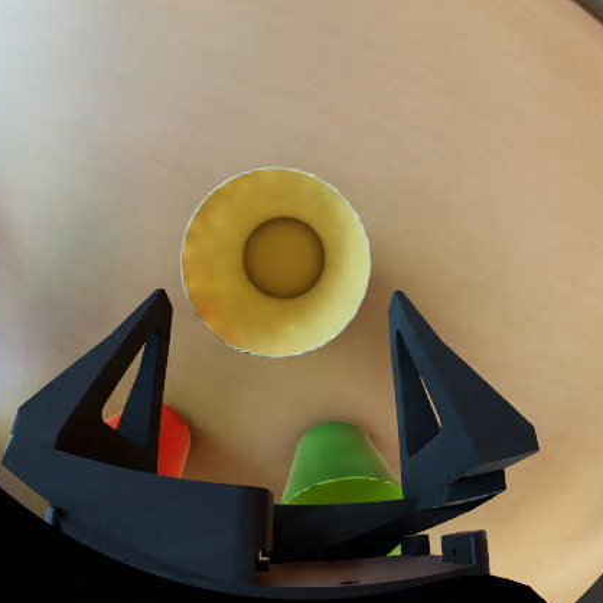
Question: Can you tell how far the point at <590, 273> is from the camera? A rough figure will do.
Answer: Its depth is about 22 cm.

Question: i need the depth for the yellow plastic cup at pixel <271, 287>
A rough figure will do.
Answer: Around 22 cm.

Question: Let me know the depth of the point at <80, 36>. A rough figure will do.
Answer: It's 19 cm away.

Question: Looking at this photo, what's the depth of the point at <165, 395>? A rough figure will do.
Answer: Approximately 23 cm.

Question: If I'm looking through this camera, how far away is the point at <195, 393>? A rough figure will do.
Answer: The camera is 23 cm from the point at <195, 393>.

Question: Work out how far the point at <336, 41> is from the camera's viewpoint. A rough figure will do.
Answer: 19 cm or so.

